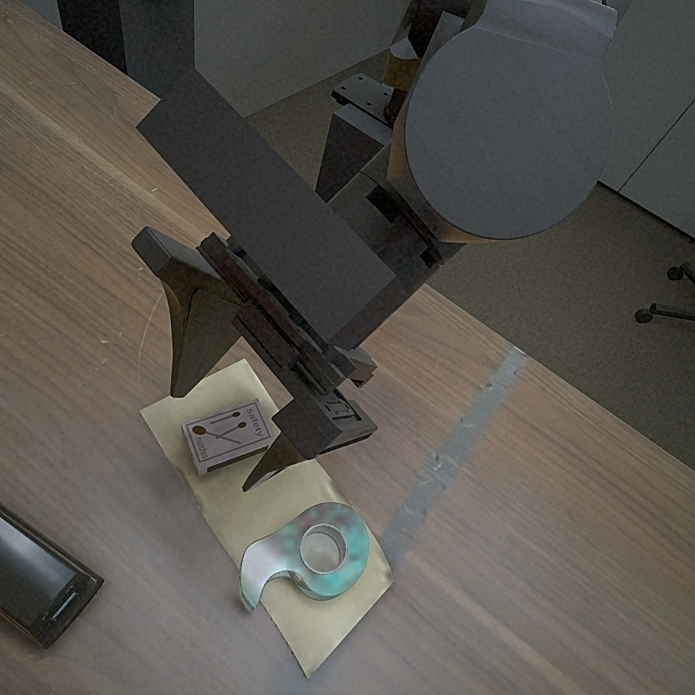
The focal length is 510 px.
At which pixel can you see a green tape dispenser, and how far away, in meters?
[337,558], 0.318 meters

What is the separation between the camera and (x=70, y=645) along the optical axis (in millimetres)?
266

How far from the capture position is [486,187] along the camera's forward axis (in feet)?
0.457

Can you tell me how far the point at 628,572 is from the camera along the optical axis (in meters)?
0.363

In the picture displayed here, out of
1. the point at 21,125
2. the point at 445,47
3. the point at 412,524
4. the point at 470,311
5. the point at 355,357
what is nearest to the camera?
the point at 445,47

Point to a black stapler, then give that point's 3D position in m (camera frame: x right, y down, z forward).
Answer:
(68,585), at (-0.138, 0.118, 0.250)

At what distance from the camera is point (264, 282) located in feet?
0.650

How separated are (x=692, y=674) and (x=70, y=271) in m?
0.524

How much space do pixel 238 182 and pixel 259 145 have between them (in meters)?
0.012

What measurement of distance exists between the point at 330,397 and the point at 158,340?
0.213 meters

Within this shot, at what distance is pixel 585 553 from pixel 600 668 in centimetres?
7.0

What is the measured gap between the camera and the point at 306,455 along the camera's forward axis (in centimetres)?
18.0

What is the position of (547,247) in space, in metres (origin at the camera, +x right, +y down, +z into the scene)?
(0.788, -0.394, 1.994)

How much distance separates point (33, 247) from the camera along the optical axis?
397mm

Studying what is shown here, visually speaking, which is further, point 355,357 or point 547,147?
point 355,357

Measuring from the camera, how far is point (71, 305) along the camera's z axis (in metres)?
0.377

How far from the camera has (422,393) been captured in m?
0.407

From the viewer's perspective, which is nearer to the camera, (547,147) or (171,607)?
(547,147)

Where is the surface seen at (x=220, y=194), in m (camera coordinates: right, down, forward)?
(-0.036, -0.043, 0.143)
